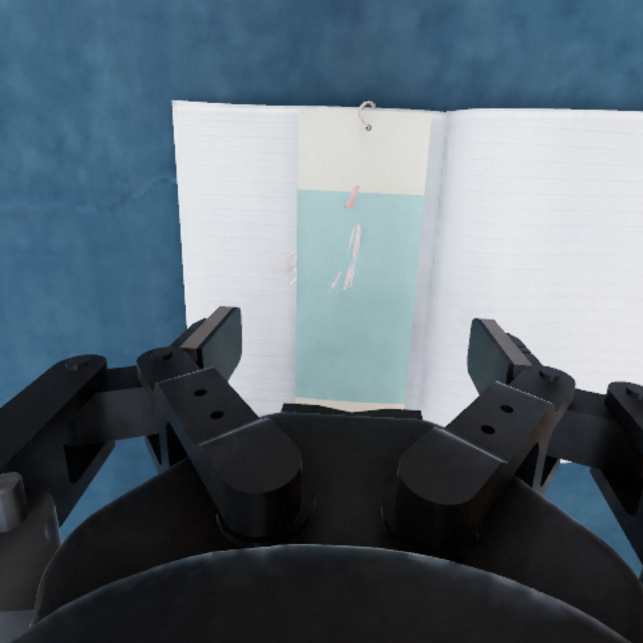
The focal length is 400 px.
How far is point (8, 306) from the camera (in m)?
0.254
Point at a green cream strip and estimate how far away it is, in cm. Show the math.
Location: (357, 282)
Edge pixels: (294, 250), (418, 262)
Size in the image = √((418 - 294)² + (262 - 250)²) = 125 px
Actual size ≈ 7.1 cm
Distance = focal length × actual size / size in the image = 400 × 7.1 / 125 = 22.7 cm
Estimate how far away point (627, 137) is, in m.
0.206
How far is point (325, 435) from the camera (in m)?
0.079
